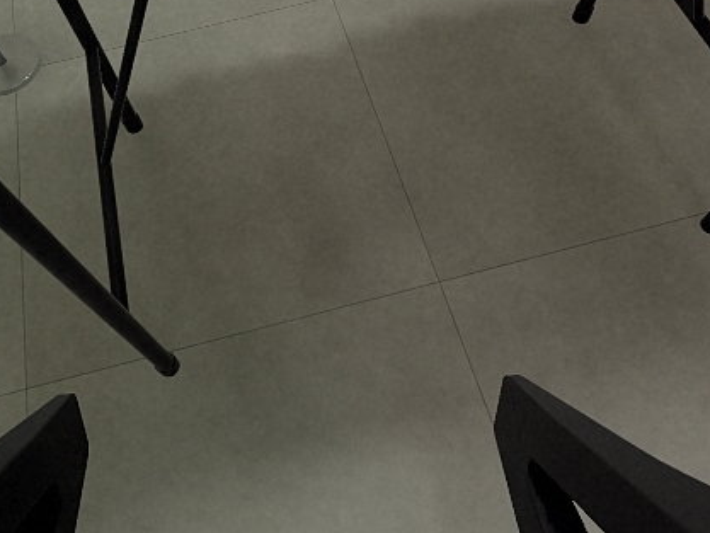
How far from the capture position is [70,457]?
99 millimetres

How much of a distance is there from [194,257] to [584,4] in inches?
30.59

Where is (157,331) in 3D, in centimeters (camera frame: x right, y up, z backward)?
(-28.3, -9.3, -85.6)

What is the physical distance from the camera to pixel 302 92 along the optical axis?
3.382 ft

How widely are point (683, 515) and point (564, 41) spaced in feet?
3.711

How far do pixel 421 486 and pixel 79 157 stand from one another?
2.416ft

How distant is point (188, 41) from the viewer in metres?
1.083

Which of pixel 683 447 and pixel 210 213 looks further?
pixel 210 213

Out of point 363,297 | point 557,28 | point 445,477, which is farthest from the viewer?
point 557,28

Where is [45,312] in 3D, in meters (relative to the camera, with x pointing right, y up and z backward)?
(-0.457, -0.068, -0.867)

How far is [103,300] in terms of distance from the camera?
1.918 feet

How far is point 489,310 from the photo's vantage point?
2.850 ft

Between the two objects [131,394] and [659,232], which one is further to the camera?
[659,232]

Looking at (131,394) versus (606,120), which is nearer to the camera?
(131,394)

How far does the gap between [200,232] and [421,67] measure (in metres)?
0.475

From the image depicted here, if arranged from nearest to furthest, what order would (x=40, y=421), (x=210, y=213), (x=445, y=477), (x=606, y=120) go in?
(x=40, y=421) → (x=445, y=477) → (x=210, y=213) → (x=606, y=120)

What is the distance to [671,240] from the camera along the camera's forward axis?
2.994 feet

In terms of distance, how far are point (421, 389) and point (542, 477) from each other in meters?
0.734

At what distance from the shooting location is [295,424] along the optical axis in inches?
31.64

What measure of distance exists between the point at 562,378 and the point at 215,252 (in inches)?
20.33

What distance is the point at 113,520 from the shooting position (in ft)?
2.474

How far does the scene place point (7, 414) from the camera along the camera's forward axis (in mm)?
807

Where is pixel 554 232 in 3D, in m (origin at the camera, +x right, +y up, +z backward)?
(0.290, 0.051, -0.919)
